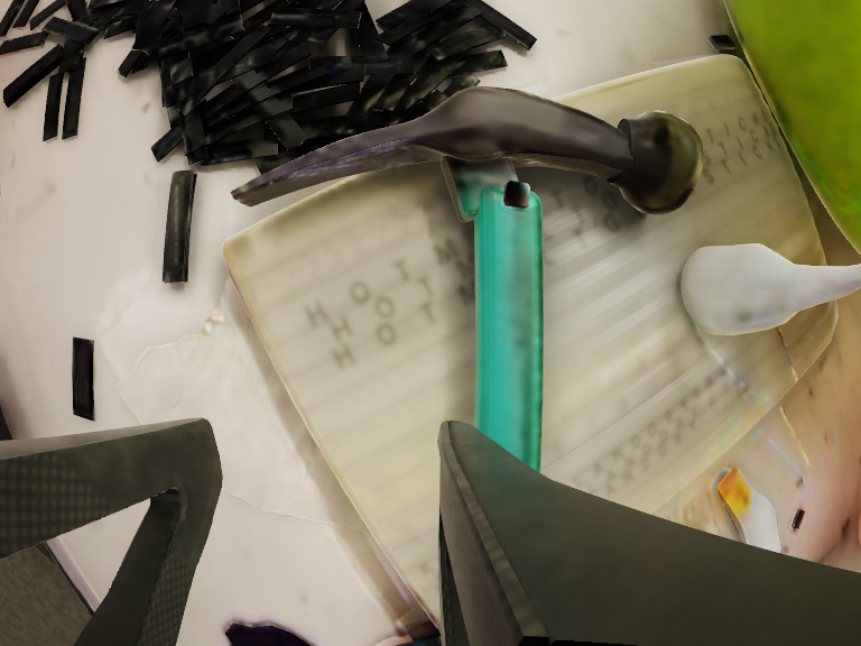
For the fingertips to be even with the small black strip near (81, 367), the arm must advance 64 millimetres.
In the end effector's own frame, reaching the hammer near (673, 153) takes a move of 94 millimetres right, 58 millimetres up and 65 millimetres forward.
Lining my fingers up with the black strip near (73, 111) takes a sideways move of 135 millimetres left.
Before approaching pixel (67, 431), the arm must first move 131 millimetres left and 41 millimetres down.
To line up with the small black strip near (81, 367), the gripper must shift left.
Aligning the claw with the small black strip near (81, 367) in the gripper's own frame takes 119 millimetres left and 15 millimetres down.
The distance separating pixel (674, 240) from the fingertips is 148 millimetres.
